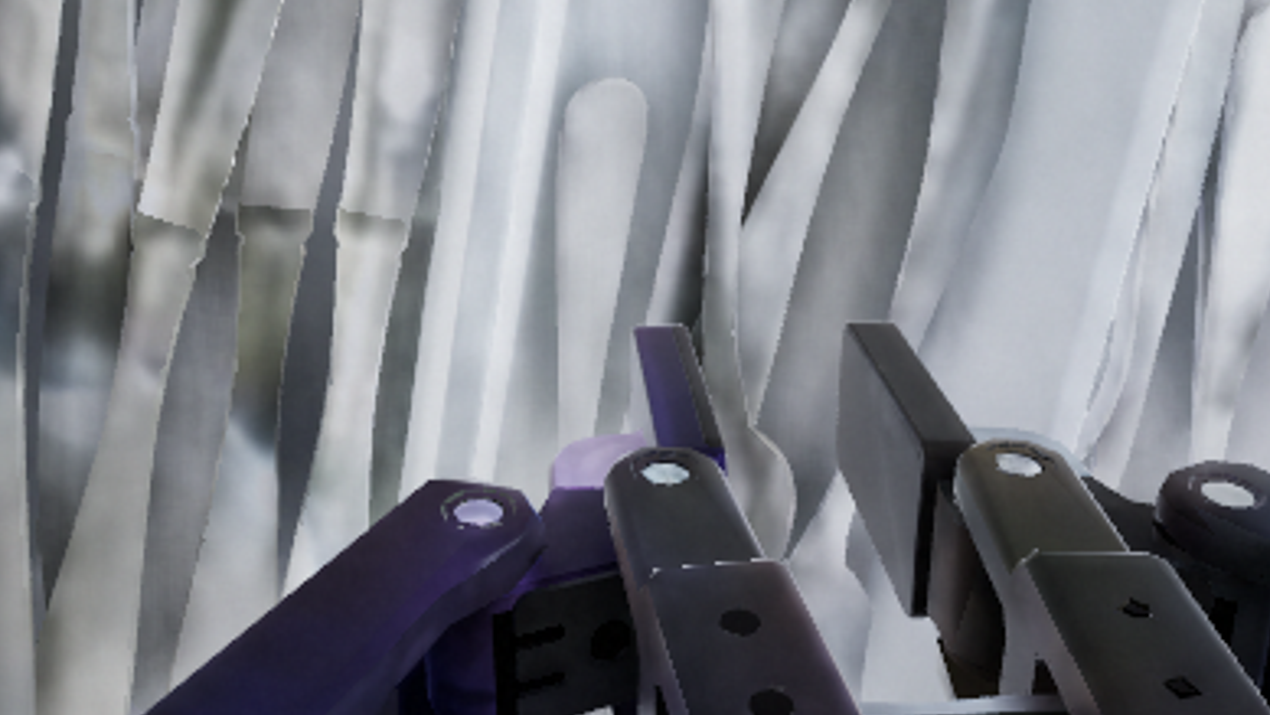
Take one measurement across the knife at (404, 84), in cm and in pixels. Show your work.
True span ≈ 1.5 cm
Endpoints: (355, 78), (443, 89)
Span in the image = √((443 − 355)² + (89 − 78)²) = 89 px
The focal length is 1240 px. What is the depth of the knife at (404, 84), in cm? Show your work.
Distance = focal length × true span / span in the image = 1240 × 1.5 / 89 = 20.9 cm
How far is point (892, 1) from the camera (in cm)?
21.3
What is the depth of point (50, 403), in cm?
21.7
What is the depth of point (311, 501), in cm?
22.2
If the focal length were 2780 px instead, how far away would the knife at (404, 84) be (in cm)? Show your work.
Distance = focal length × true span / span in the image = 2780 × 1.5 / 89 = 46.9 cm
